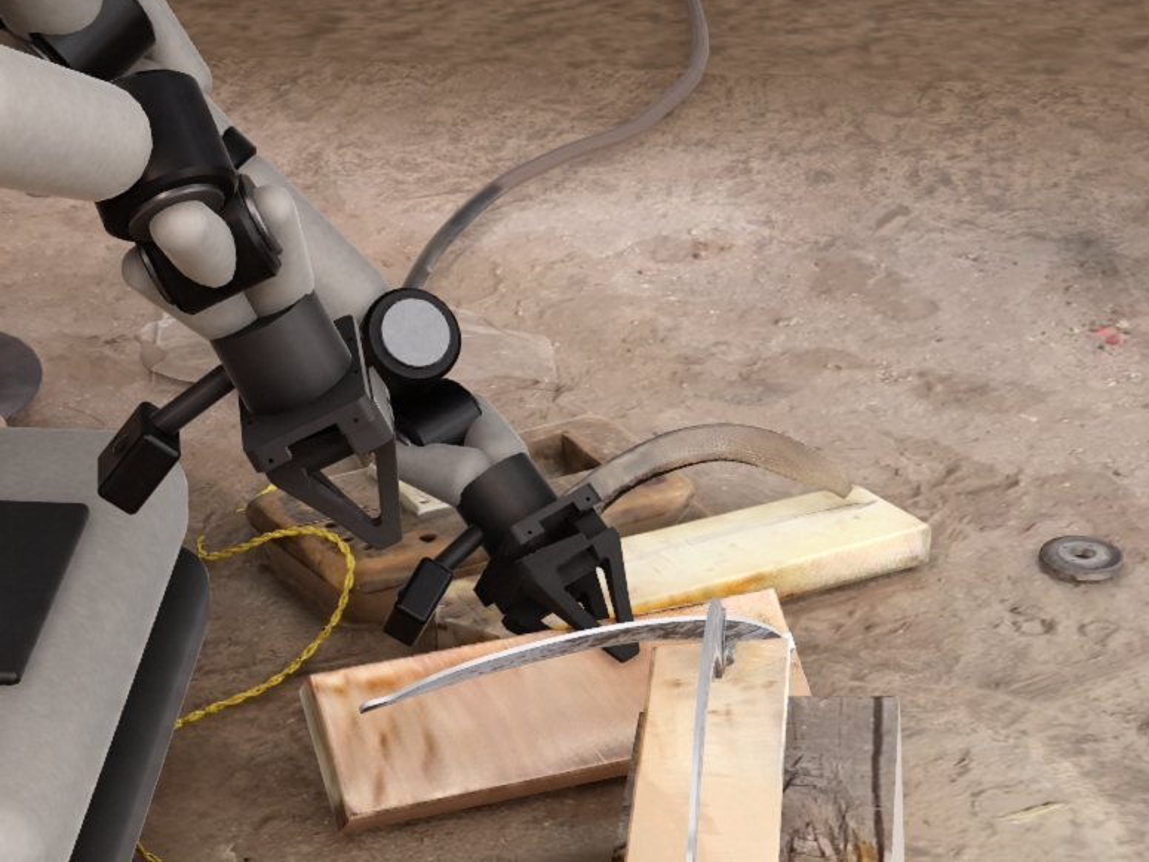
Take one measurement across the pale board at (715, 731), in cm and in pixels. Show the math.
Actual size ≈ 8.0 cm
Edges: (642, 727), (785, 735)
Size in pixels = sqrt((785 - 642)^2 + (735 - 727)^2) = 143 px
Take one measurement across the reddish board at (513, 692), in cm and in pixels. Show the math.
Actual size ≈ 9.6 cm
Edges: (503, 638), (534, 793)
Size in pixels = sqrt((534 - 503)^2 + (793 - 638)^2) = 158 px
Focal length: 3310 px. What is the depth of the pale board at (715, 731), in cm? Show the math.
Depth = focal length * actual size / size in pixels = 3310 * 8.0 / 143 = 185.2 cm
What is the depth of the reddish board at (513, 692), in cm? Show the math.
Depth = focal length * actual size / size in pixels = 3310 * 9.6 / 158 = 201.1 cm
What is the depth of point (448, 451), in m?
2.065
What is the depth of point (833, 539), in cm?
226.2
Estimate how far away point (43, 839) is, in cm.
162.8
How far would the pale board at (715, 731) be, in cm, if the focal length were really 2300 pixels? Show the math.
Depth = focal length * actual size / size in pixels = 2300 * 8.0 / 143 = 128.7 cm
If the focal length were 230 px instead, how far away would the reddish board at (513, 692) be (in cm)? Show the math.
Depth = focal length * actual size / size in pixels = 230 * 9.6 / 158 = 14.0 cm
